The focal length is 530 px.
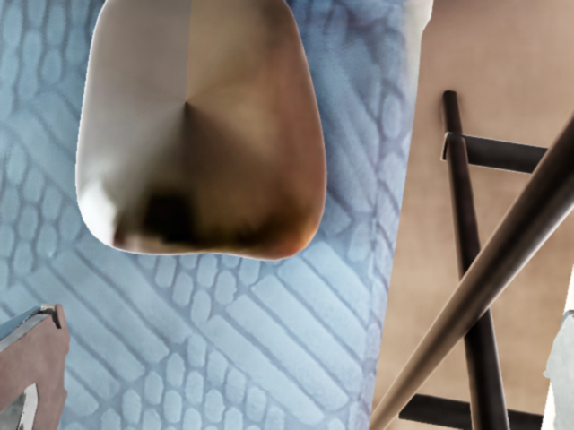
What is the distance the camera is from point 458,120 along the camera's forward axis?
0.58 metres

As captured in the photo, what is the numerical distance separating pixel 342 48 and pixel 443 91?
457 millimetres

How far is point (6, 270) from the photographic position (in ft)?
0.71

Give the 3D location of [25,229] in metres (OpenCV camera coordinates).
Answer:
(-0.106, 0.006, 0.216)

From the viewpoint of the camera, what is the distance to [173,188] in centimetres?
16.3

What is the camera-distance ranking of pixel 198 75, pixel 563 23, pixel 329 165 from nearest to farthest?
1. pixel 198 75
2. pixel 329 165
3. pixel 563 23

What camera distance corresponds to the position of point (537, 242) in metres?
0.29

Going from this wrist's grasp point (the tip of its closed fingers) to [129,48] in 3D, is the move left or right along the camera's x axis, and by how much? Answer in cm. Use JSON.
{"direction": "left", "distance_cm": 5.3}

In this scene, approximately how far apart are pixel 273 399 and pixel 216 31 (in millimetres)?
142

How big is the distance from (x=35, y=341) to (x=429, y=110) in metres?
0.60

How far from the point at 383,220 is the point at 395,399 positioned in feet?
1.25

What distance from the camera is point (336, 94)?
8.17 inches

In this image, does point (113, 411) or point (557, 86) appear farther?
point (557, 86)

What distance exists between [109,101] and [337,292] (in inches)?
4.36

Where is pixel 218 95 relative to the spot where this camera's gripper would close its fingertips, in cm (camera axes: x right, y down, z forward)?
(-2.5, -5.9, 6.8)

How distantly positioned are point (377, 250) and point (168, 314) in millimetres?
88

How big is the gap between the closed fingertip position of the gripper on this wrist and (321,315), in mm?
117

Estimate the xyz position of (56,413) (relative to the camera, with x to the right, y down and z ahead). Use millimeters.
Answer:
(-42, 36, 97)

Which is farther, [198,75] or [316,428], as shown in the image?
[316,428]

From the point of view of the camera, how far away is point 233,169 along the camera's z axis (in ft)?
0.55

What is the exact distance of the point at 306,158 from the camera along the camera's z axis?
0.18 m

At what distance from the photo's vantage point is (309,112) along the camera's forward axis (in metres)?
0.18

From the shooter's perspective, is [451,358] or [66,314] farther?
[451,358]

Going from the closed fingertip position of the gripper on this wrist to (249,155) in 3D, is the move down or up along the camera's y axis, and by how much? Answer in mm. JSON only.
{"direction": "up", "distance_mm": 41}

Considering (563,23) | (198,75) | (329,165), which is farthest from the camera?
(563,23)

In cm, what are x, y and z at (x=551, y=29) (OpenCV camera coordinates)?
(30.5, -21.5, 61.7)

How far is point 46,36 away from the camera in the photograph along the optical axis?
21.1cm
